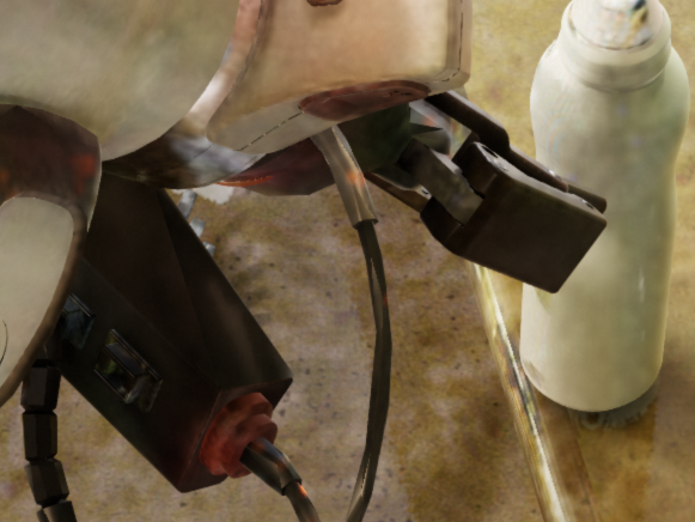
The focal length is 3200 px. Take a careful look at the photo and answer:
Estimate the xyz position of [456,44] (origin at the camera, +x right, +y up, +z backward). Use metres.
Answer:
(0.028, 0.055, -0.811)

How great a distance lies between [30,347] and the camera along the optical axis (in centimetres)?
79.0

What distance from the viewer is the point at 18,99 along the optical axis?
761 millimetres

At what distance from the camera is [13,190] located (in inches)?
29.63

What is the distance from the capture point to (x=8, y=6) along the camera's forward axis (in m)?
0.737

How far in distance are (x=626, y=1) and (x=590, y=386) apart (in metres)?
0.183

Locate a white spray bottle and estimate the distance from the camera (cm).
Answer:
(622,125), 102.8 cm

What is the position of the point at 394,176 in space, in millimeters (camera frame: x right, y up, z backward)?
(13, 24, -911)

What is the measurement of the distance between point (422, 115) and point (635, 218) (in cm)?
17.7

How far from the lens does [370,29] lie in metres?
0.811

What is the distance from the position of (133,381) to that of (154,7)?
12.0 cm

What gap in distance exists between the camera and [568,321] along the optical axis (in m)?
1.110

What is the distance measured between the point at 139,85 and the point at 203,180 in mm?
64

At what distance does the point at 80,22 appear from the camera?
757 mm

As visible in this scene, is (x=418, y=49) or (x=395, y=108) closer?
(x=418, y=49)

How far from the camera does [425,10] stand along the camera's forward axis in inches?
31.84

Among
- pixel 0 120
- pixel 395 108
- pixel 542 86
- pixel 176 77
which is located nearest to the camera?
pixel 0 120

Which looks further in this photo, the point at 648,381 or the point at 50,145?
the point at 648,381
